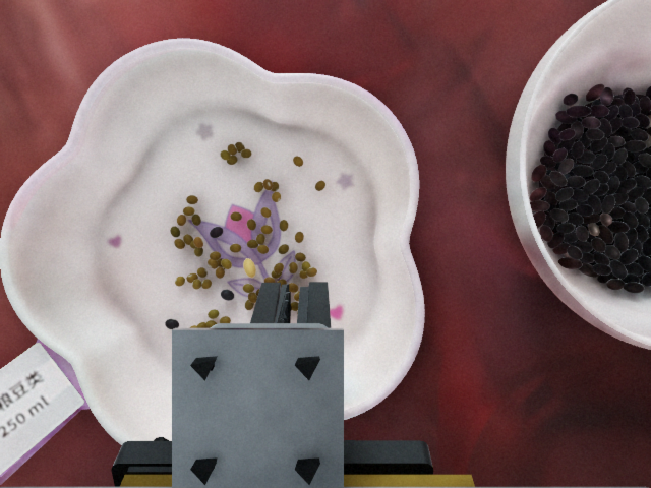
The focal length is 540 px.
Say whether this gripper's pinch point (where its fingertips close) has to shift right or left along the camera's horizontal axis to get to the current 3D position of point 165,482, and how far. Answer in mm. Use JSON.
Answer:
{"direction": "left", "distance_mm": 20}

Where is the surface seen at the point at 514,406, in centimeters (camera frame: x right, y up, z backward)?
(7.8, -6.7, -22.4)

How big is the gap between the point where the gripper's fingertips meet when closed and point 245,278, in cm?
4.0

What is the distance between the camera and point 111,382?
199 millimetres

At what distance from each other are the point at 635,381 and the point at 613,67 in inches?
5.02

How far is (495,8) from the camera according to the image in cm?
22.7

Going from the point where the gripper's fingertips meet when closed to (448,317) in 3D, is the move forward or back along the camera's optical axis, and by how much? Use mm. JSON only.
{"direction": "forward", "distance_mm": 33}

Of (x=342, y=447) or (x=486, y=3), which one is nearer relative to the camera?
(x=342, y=447)

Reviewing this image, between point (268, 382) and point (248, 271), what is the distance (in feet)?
0.441

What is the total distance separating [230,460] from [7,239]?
5.54 inches

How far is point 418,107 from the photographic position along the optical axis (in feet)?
0.742

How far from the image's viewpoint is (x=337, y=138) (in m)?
0.220

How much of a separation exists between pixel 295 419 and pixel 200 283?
141 millimetres

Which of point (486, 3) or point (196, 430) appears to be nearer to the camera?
point (196, 430)

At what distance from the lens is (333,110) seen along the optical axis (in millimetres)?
208

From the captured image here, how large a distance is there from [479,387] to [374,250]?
72 mm

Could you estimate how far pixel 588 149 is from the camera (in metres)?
0.213

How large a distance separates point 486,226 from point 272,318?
0.108 metres

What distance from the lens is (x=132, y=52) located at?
0.184 metres

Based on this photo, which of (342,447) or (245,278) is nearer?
(342,447)

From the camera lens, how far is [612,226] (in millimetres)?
205

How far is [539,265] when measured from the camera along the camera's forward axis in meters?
0.172

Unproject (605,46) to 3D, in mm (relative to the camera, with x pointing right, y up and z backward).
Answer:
(101, 71, -194)

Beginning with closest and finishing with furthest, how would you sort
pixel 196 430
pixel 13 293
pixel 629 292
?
pixel 196 430, pixel 13 293, pixel 629 292

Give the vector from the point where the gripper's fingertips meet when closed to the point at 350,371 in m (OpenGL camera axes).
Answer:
(0.020, -0.023, -0.018)

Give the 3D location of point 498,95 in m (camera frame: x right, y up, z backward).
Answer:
(0.073, 0.062, -0.226)

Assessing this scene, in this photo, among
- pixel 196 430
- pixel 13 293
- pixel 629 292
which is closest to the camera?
pixel 196 430
